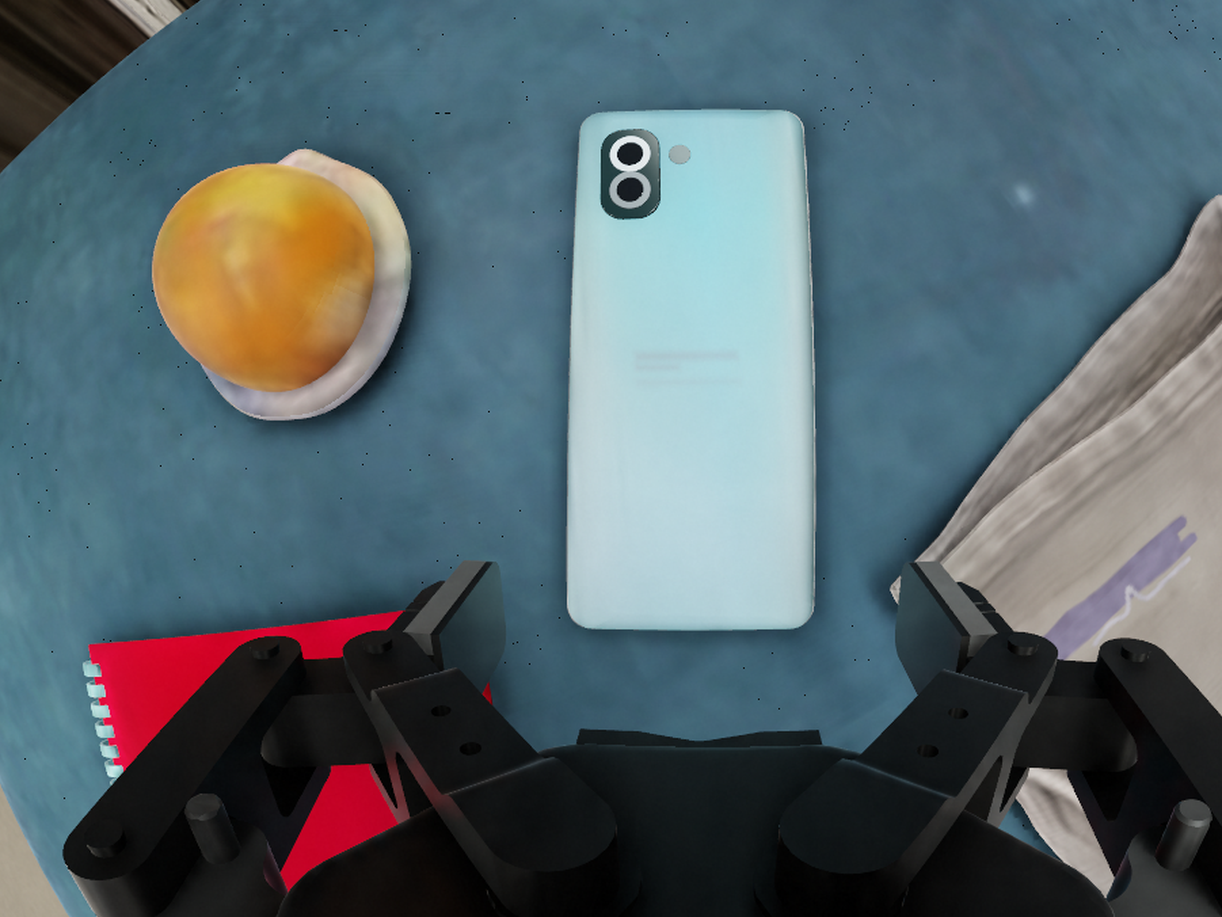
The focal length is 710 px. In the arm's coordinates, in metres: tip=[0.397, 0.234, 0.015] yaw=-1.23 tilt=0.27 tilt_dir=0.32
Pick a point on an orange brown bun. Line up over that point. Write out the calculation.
Orange brown bun: pixel (270, 300)
Where the gripper would land: (700, 569)
Offset right in the picture ≈ -0.118 m
Offset up in the picture ≈ 0.073 m
Picture right, in the arm's axes = (cos(yaw), sin(yaw)) = (cos(-1.23), sin(-1.23)) = (0.334, -0.942)
Picture up, in the arm's axes = (-sin(yaw), cos(yaw)) = (0.942, 0.334)
Move = offset right · picture right + offset up · picture up = -0.118 · (0.334, -0.942) + 0.073 · (0.942, 0.334) = (0.029, 0.136) m
Target = tip + move = (0.397, 0.234) + (0.029, 0.136) = (0.426, 0.370) m
Length of the move = √(0.029² + 0.136²) = 0.139 m
Lined up before the move (within 0.02 m)? 0.139 ≥ 0.02, so no
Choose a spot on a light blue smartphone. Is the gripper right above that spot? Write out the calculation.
Light blue smartphone: pixel (673, 278)
Where the gripper would land: (700, 569)
Offset right in the picture ≈ -0.008 m
Offset up in the picture ≈ 0.085 m
Picture right, in the arm's axes = (cos(yaw), sin(yaw)) = (cos(-1.23), sin(-1.23)) = (0.334, -0.942)
Picture up, in the arm's axes = (-sin(yaw), cos(yaw)) = (0.942, 0.334)
Move = offset right · picture right + offset up · picture up = -0.008 · (0.334, -0.942) + 0.085 · (0.942, 0.334) = (0.077, 0.036) m
Target = tip + move = (0.397, 0.234) + (0.077, 0.036) = (0.474, 0.270) m
Length of the move = √(0.077² + 0.036²) = 0.085 m
Lined up (within 0.02 m)? 0.085 ≥ 0.02, so no
